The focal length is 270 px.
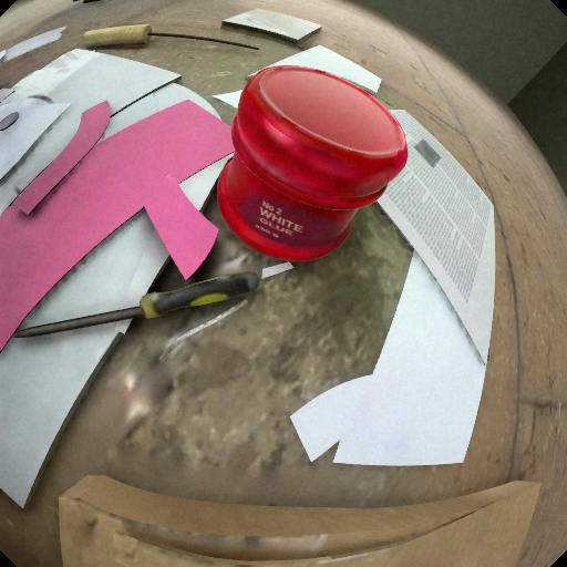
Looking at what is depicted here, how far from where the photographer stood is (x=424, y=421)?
0.14 meters

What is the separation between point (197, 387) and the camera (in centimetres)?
11.9

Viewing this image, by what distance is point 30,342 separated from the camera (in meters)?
0.09

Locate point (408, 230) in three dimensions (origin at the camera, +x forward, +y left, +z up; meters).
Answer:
(0.193, -0.098, 0.042)

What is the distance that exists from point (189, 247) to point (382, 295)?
0.401 feet

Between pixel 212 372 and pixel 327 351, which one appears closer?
pixel 212 372

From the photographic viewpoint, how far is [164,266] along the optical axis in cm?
13.2

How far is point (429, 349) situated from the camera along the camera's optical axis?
163mm

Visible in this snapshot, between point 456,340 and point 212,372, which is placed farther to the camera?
point 456,340

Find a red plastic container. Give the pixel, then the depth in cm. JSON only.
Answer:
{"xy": [284, 213], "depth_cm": 12.3}

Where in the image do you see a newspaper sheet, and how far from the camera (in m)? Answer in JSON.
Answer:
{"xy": [456, 237], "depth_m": 0.216}

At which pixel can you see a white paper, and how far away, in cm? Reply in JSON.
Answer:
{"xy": [409, 425], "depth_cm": 13.9}

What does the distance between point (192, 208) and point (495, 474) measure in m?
0.33

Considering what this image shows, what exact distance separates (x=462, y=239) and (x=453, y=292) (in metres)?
0.07

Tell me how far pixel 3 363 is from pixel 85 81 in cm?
26.8

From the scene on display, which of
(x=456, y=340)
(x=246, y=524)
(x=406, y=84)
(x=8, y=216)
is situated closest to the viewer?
(x=246, y=524)

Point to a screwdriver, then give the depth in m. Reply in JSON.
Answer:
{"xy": [225, 290], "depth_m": 0.125}

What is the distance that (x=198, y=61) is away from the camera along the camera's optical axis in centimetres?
22.0

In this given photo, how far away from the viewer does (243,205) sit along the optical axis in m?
0.13

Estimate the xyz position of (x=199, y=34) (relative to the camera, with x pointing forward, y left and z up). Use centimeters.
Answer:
(25.3, 12.0, 35.7)

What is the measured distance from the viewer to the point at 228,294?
0.13m
